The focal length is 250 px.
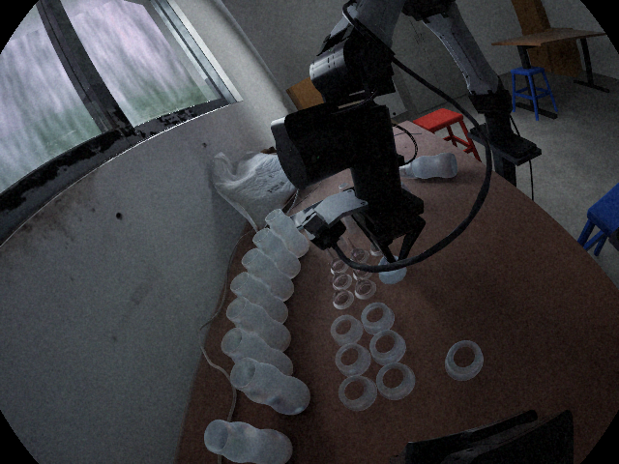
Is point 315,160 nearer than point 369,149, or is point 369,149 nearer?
point 315,160

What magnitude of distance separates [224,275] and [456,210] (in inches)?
22.28

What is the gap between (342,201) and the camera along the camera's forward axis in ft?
0.936

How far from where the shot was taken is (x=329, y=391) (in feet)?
0.859

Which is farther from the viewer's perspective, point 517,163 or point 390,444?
point 517,163

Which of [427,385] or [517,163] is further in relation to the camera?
[517,163]

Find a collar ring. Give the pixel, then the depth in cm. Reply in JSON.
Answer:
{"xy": [361, 405], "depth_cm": 21.8}

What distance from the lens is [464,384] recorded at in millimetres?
186

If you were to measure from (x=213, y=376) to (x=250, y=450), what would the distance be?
236 mm

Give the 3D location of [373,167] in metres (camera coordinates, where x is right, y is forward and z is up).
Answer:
(0.069, 0.251, 0.069)

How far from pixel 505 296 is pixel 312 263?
1.121 ft

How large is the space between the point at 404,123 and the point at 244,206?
0.631 meters

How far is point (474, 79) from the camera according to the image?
329 mm

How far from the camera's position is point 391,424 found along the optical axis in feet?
0.638

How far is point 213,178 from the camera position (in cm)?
73.5

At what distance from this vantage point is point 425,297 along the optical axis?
0.295 meters

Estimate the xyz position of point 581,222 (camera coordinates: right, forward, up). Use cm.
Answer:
(142.3, 71.2, 4.8)

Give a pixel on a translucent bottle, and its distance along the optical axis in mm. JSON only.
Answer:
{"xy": [230, 440], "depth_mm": 163}

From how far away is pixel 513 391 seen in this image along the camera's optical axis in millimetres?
146
